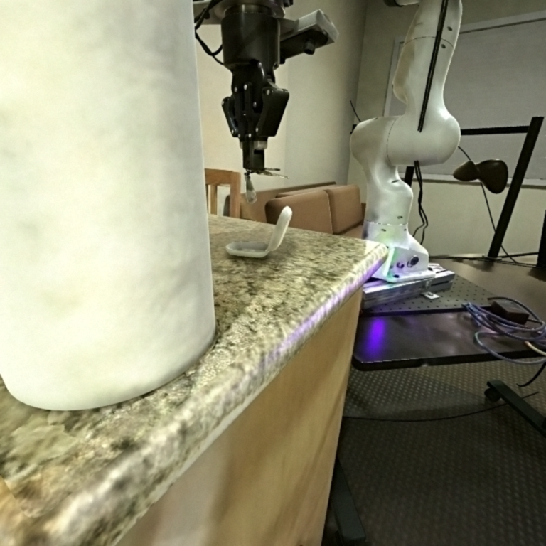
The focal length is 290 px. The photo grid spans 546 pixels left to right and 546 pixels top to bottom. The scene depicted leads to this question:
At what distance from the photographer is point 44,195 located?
4.54 inches

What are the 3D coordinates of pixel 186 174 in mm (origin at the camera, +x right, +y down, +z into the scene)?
(-46, -52, 153)

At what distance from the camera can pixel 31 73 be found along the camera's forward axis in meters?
0.102

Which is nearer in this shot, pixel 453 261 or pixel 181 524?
pixel 181 524

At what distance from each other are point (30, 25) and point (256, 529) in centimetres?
46.4

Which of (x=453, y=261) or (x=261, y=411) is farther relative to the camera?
(x=453, y=261)

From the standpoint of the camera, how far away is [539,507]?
99.8 centimetres

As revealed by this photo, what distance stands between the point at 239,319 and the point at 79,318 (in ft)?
0.417

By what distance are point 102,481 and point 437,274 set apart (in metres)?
0.875

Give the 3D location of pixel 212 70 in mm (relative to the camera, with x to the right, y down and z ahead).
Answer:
(-325, -1085, 1550)

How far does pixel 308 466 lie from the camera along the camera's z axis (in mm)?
486

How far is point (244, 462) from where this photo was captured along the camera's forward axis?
27.4 cm

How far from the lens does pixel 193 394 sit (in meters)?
0.168

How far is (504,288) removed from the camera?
87.6 centimetres

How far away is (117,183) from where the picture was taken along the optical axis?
4.94 inches

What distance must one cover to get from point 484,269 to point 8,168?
1.247m

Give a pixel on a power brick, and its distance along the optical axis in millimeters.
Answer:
(512, 311), 683 millimeters
